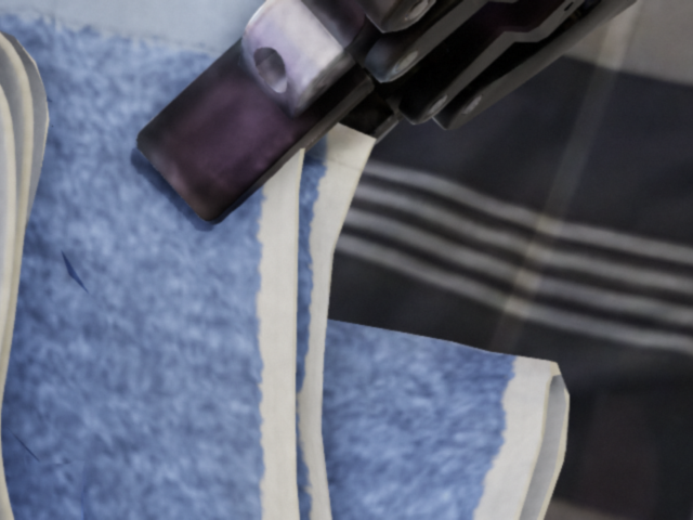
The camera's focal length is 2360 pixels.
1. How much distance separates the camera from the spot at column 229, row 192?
40.7 cm
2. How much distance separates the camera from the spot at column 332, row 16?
39.5 cm
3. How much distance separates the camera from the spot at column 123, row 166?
41.6 cm
